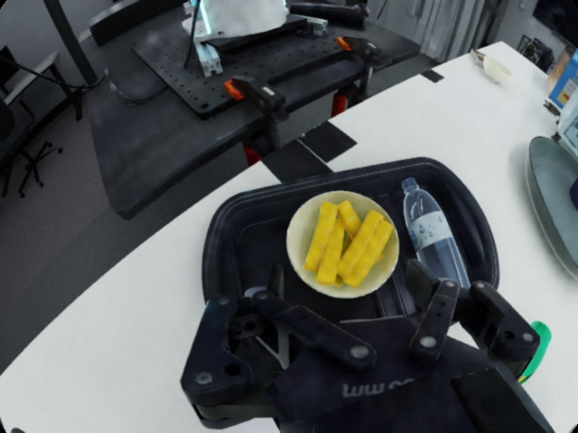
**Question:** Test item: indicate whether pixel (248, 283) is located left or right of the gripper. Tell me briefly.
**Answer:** Pretty sure it's left.

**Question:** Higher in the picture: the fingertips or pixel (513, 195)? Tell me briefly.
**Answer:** Pixel (513, 195) is higher in the picture.

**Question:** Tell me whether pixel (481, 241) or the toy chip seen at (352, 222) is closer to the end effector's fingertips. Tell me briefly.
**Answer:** My pick is the toy chip seen at (352, 222).

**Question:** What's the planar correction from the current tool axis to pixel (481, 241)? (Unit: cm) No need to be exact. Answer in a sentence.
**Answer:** It's 14 centimeters right and 1 centimeter up in the gripper's frame.

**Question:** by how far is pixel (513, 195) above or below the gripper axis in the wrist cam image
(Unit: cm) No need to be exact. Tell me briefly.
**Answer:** Estimate: 5 centimeters up.

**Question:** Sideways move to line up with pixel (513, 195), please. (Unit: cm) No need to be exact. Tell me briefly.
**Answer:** Roughly 25 centimeters right.

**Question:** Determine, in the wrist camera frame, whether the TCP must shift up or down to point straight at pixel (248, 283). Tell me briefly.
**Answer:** Move the hand down.

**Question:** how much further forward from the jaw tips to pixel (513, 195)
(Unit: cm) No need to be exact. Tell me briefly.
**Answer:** Pixel (513, 195) is 8 centimeters ahead.

